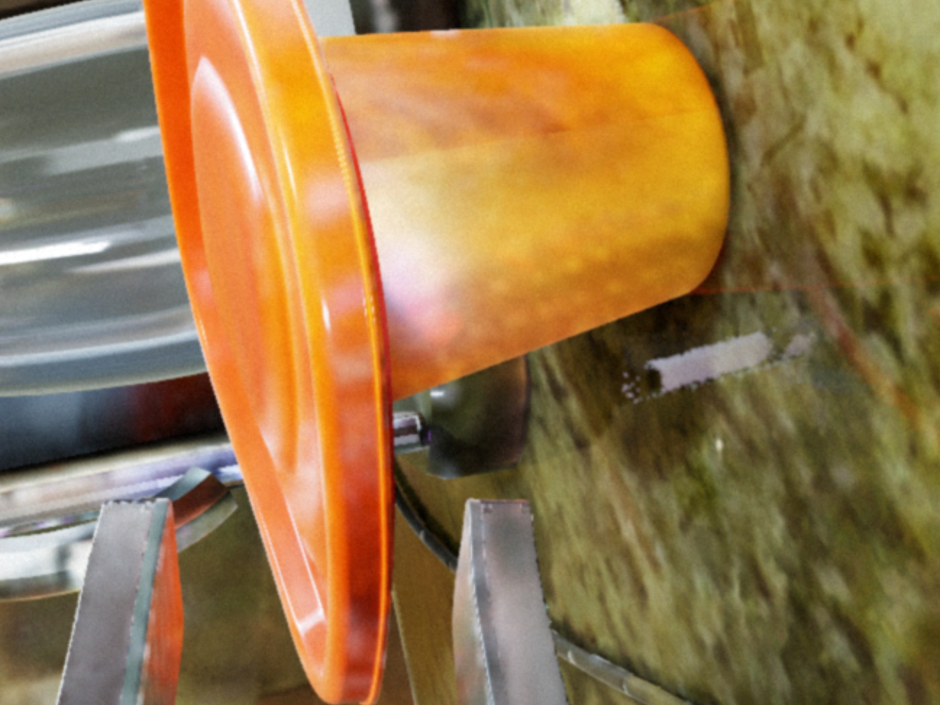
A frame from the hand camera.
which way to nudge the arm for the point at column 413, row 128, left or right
Right.
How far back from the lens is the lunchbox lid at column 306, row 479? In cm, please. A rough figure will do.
22 cm.
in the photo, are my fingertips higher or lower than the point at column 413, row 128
Lower.
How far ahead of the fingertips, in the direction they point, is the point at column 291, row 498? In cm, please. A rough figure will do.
9 cm.
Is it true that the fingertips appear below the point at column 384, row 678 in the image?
No.
